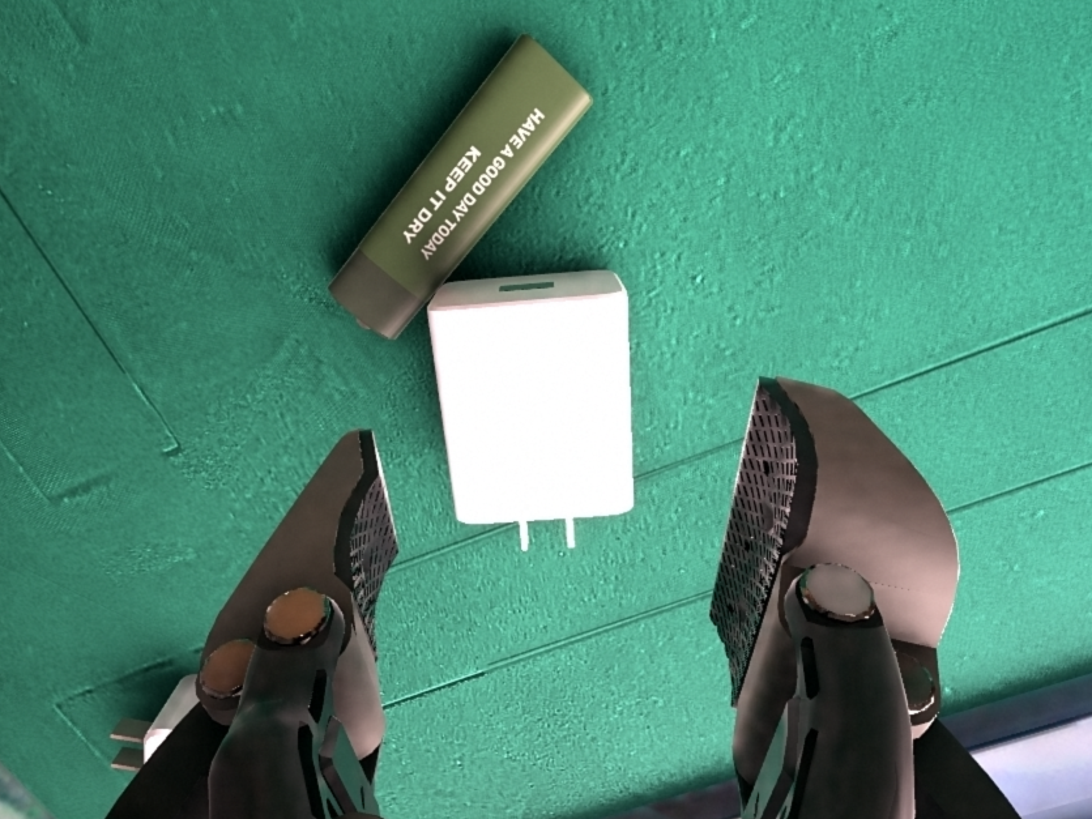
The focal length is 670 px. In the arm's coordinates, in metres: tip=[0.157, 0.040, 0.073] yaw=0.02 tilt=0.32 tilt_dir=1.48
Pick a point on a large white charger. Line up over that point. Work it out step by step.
Large white charger: pixel (534, 457)
Where the gripper would land: (553, 379)
Offset right in the picture: about -0.005 m
Offset up in the picture: about -0.021 m
Picture right, in the arm's axes = (cos(yaw), sin(yaw)) = (cos(0.02), sin(0.02)) = (1.000, 0.020)
Picture up, in the arm's axes = (-sin(yaw), cos(yaw)) = (-0.020, 1.000)
Move = offset right * picture right + offset up * picture up = -0.005 * (1.000, 0.020) + (-0.021) * (-0.020, 1.000) = (-0.005, -0.021) m
Goal = tip + move = (0.157, 0.040) + (-0.005, -0.021) = (0.152, 0.019) m
Distance to move = sqrt((-0.005)^2 + (-0.021)^2) = 0.022 m
Already lined up (within 0.02 m)? 0.022 >= 0.02, so no
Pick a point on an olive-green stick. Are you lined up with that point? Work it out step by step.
Olive-green stick: pixel (409, 238)
Where the gripper would land: (553, 379)
Offset right in the picture: about -0.035 m
Offset up in the picture: about 0.032 m
Picture right, in the arm's axes = (cos(yaw), sin(yaw)) = (cos(0.02), sin(0.02)) = (1.000, 0.020)
Picture up, in the arm's axes = (-sin(yaw), cos(yaw)) = (-0.020, 1.000)
Move = offset right * picture right + offset up * picture up = -0.035 * (1.000, 0.020) + 0.032 * (-0.020, 1.000) = (-0.036, 0.031) m
Goal = tip + move = (0.157, 0.040) + (-0.036, 0.031) = (0.121, 0.071) m
Distance to move = sqrt((-0.036)^2 + 0.031^2) = 0.048 m
Lined up (within 0.02 m)? 0.048 >= 0.02, so no
